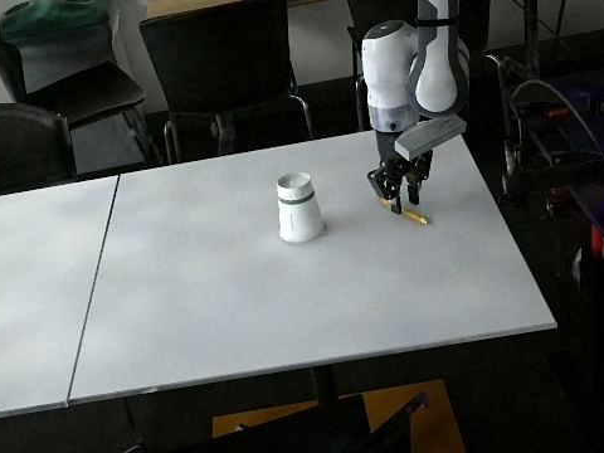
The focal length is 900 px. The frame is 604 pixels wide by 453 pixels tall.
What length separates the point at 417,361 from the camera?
8.016 ft

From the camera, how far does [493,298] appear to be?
1.447 metres

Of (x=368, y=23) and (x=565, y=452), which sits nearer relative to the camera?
(x=565, y=452)

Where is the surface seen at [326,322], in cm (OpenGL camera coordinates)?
(4.0, -15.6, -146.1)

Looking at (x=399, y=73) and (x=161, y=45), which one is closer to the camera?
(x=399, y=73)

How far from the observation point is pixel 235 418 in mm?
2361

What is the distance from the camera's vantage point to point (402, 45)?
150.1cm

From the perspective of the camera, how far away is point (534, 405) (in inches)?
88.23

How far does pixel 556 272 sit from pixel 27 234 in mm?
1062

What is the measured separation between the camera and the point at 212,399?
8.002 ft

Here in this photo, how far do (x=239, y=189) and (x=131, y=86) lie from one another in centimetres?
152.9

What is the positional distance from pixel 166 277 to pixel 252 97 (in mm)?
1378

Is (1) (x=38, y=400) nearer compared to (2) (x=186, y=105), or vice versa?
(1) (x=38, y=400)

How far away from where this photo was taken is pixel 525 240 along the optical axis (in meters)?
2.845

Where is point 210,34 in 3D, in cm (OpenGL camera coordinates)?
(-28.0, 58.8, -275.5)

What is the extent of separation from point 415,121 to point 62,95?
2.075 meters

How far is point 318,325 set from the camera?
1.458 meters
